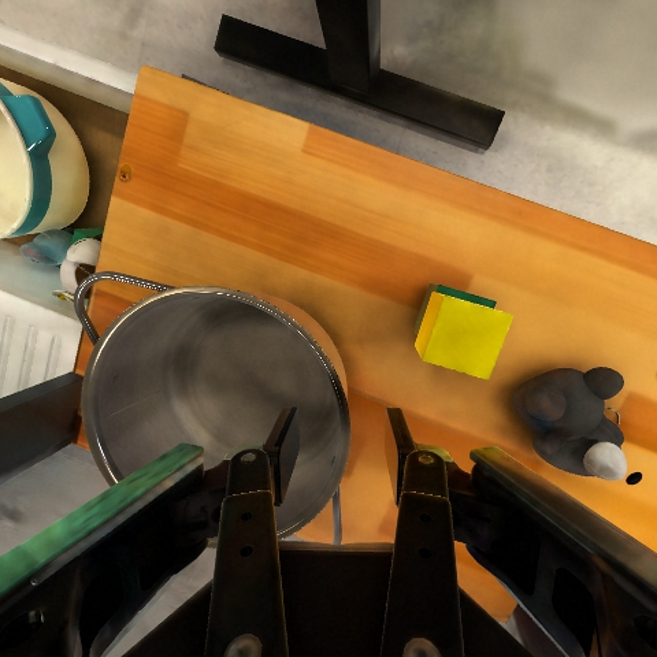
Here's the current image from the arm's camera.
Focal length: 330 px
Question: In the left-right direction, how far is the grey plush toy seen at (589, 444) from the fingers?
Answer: Right 12.6 centimeters

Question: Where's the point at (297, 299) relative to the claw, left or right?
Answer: Left

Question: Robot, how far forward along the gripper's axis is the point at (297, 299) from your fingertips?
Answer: Approximately 6.3 centimeters

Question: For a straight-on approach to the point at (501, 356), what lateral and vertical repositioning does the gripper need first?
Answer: Right 9.4 centimeters, up 1.7 centimeters

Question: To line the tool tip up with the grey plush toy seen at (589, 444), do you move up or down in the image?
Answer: Down

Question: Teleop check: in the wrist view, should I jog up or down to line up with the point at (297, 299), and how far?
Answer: Up 4.9 centimeters

